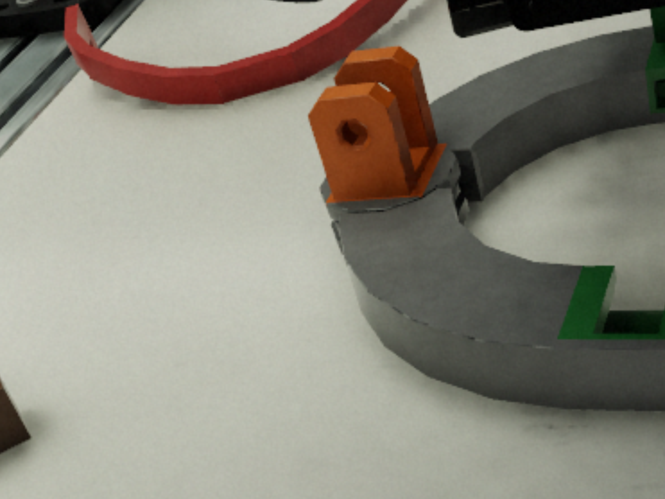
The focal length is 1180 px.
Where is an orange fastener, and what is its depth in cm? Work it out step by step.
Location: (371, 149)
Opposite edges: (354, 50), (389, 197)
Span in the image = √((389 - 354)² + (197 - 50)²) = 151 px
Actual span ≈ 3.9 cm
Depth = focal length × actual span / span in the image = 1180 × 3.9 / 151 = 30.5 cm
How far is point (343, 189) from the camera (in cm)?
29.5
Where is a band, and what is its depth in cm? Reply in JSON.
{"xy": [196, 81], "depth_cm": 40.3}
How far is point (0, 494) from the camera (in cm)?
26.7
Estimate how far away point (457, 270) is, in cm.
26.0
